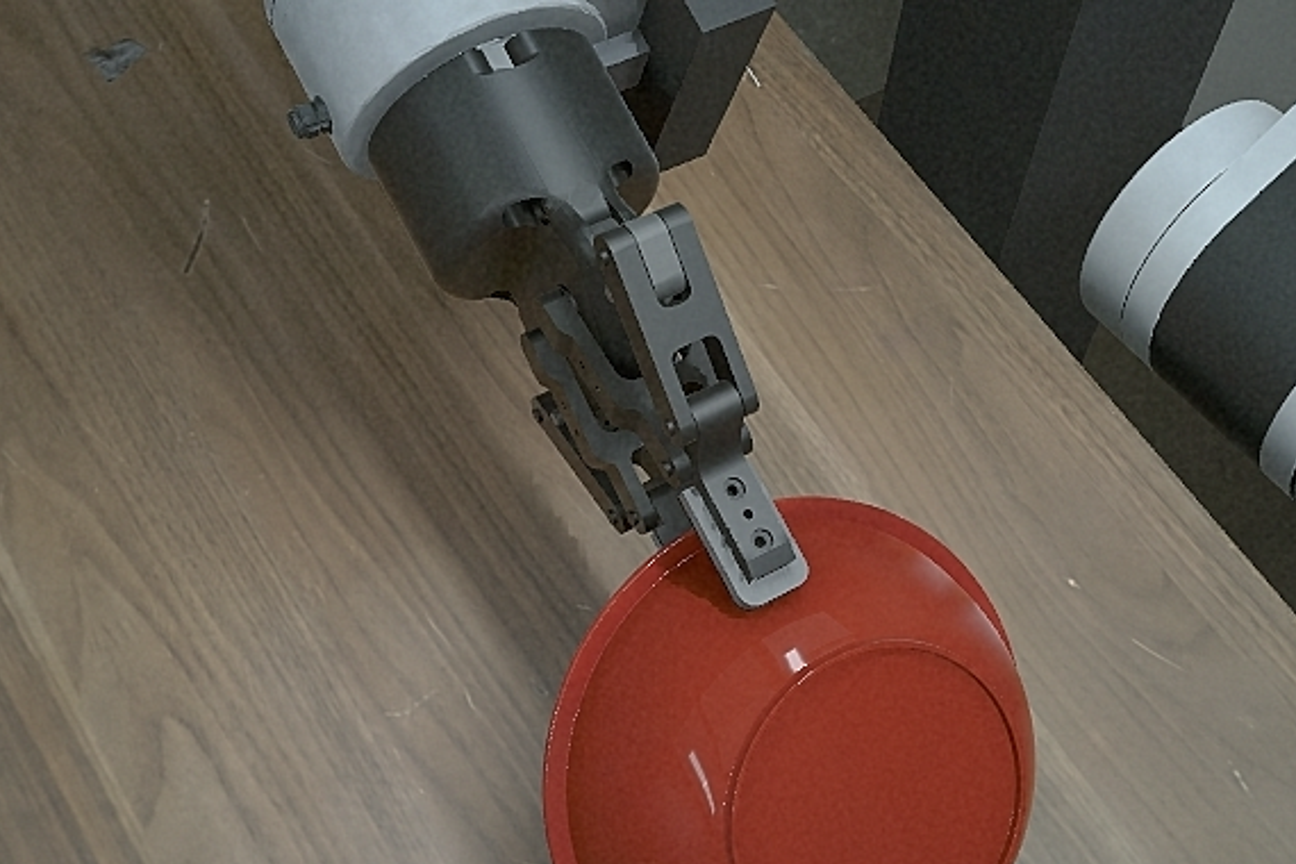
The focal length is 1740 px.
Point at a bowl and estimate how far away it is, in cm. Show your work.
Location: (801, 721)
Edge pixels: (548, 844), (1020, 679)
Size in pixels = sqrt((1020 - 548)^2 + (844 - 679)^2) = 500 px
Real size: about 14.5 cm
Distance = focal length * real size / size in pixels = 1740 * 14.5 / 500 = 50.5 cm
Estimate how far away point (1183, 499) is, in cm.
66.2
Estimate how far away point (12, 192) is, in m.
0.694
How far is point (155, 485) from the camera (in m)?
0.631
